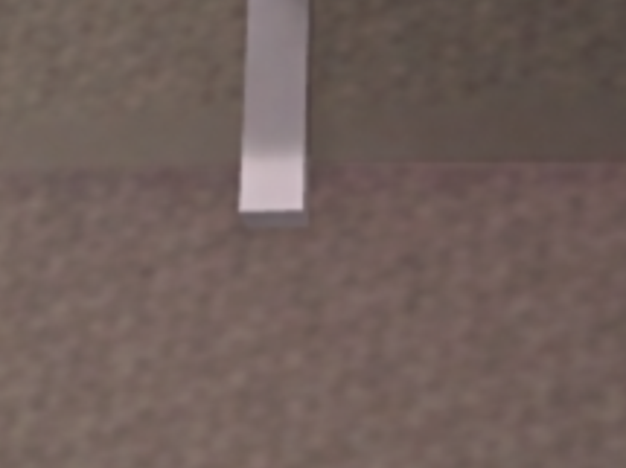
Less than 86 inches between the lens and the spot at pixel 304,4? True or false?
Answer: True
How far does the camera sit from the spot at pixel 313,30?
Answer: Depth: 41.9 inches.
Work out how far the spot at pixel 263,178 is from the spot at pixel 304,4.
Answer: Roughly 6.2 inches.
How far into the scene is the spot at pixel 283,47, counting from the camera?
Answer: The camera is 40.1 inches from the spot at pixel 283,47.
